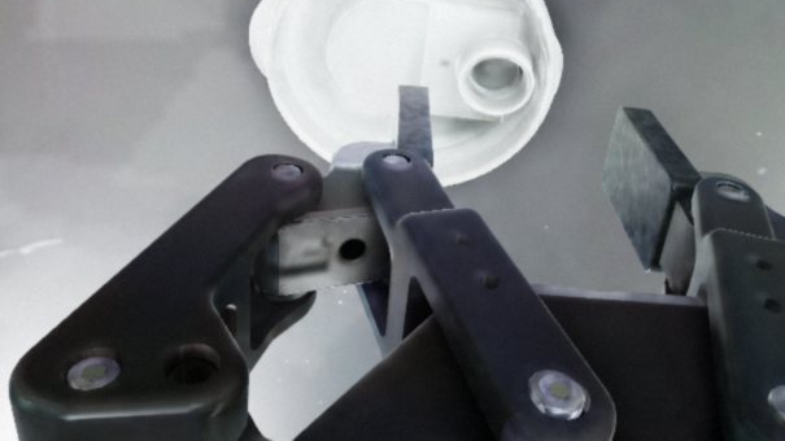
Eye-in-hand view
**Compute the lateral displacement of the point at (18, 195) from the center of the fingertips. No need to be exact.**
left: 17 centimetres

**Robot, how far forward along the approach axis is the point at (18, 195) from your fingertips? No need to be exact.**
approximately 7 centimetres

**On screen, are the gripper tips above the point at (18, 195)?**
yes

